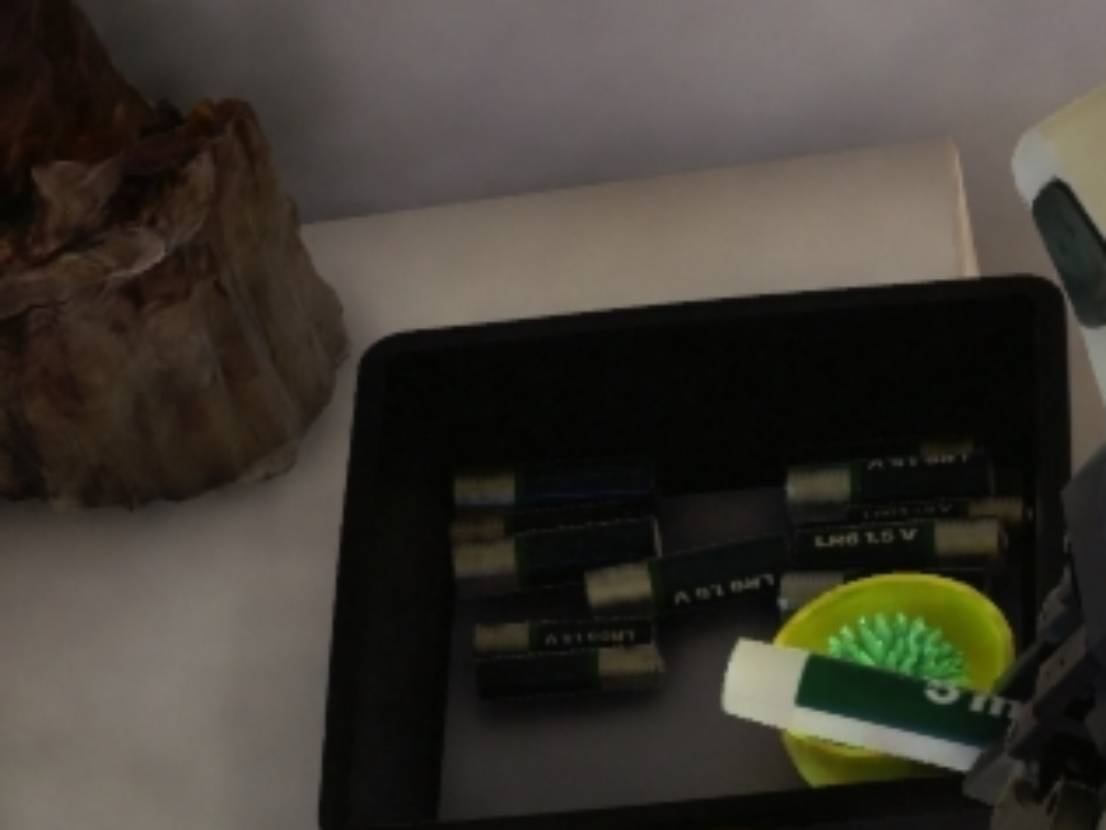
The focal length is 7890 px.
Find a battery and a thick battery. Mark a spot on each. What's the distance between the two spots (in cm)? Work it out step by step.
Battery: at (617, 583), depth ≈ 188.2 cm
Thick battery: at (568, 481), depth ≈ 190.9 cm
Gap in the image plane ≈ 2.8 cm
Depth gap = 190.9 - 188.2 = 2.7 cm
Total distance = √(gap in the image plane² + depth gap²) = √(2.8² + 2.7²) = 3.9 cm
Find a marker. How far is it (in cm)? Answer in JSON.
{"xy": [862, 702], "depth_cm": 172.6}
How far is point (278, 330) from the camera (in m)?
1.94
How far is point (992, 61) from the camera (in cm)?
199.0
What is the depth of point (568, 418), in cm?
191.1
